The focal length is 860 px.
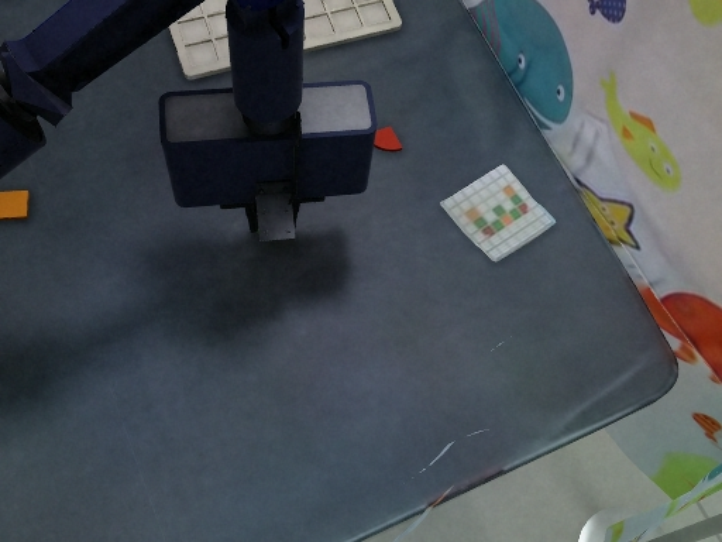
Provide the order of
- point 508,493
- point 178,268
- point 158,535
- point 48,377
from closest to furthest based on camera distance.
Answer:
1. point 158,535
2. point 48,377
3. point 178,268
4. point 508,493

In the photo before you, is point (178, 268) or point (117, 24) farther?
point (178, 268)

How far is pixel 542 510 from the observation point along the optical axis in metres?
1.41

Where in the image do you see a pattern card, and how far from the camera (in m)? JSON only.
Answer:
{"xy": [484, 209], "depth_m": 0.784}

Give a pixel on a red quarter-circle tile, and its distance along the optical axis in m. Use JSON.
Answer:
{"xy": [381, 141], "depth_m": 0.804}

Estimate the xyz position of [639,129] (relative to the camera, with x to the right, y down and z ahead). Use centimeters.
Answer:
(23.5, -11.9, 72.3)

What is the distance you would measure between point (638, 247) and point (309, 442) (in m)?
0.36

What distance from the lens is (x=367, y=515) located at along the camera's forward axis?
0.66m

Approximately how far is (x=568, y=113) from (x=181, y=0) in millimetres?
412

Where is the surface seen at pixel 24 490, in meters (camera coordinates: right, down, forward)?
(-0.254, 0.166, 0.649)

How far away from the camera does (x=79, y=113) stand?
79.6 cm

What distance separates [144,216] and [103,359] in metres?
0.13

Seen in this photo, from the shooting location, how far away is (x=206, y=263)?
742mm

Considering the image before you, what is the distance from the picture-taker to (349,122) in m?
0.60

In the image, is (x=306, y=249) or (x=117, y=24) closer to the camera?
(x=117, y=24)

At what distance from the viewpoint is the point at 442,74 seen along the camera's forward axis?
0.85m

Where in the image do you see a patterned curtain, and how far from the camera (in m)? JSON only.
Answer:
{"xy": [711, 474], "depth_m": 0.706}

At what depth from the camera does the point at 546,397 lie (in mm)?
714

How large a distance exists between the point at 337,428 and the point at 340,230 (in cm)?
17.9

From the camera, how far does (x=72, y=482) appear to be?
655 mm
